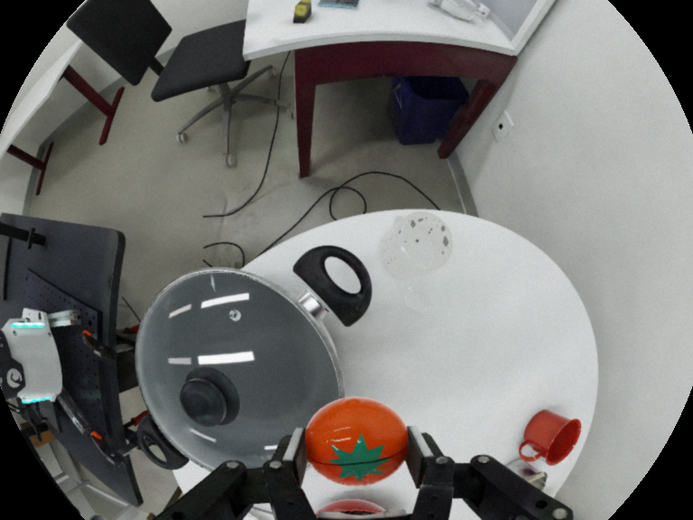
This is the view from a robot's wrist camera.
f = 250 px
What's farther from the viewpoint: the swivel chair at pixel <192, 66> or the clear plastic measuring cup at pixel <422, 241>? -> The swivel chair.
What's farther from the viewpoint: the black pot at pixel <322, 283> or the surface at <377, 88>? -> The surface at <377, 88>.
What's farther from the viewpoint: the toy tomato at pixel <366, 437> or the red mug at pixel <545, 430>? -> The red mug.
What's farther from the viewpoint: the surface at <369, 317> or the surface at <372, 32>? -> The surface at <372, 32>.
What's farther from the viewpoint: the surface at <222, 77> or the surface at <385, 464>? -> The surface at <222, 77>.
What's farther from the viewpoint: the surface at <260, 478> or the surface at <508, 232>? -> The surface at <508, 232>.
